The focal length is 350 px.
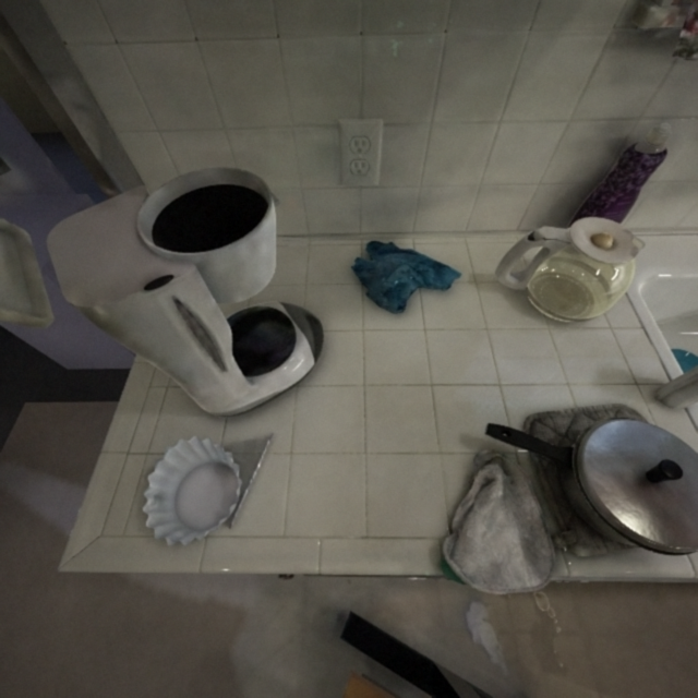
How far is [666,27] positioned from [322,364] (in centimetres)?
66.9

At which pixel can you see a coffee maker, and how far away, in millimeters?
[148,276], 319 millimeters

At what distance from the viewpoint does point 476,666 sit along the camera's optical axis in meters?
1.088

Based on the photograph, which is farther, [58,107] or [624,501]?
[58,107]

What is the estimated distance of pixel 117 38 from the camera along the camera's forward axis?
48.0cm

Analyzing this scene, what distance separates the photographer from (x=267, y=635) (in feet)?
3.739

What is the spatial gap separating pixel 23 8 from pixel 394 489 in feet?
2.604

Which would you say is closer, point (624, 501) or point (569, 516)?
point (624, 501)

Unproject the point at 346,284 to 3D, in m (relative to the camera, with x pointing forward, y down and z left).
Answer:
(0.703, -0.130, 0.005)

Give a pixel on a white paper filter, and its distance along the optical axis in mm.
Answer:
(200, 489), 506 mm

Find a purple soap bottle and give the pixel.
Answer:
(621,184)

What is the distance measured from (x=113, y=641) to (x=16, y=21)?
157.3 cm

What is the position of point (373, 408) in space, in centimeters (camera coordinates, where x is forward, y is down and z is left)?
(56.5, 9.6, -3.9)

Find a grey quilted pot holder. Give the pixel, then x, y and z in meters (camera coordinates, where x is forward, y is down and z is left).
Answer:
(581,539), at (0.457, 0.248, -0.303)

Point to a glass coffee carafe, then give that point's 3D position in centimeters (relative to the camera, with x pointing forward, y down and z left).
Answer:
[576, 267], at (55.1, -12.8, -35.7)

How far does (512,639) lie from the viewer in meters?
1.119

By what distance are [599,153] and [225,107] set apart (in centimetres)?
63.6

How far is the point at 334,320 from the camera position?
0.657m

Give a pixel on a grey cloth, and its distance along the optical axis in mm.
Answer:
(513, 528), 463 mm

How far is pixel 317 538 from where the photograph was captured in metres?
0.472

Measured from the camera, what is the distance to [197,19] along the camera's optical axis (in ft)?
1.516

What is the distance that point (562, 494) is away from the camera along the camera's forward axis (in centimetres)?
48.7

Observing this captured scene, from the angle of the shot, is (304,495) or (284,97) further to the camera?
(284,97)
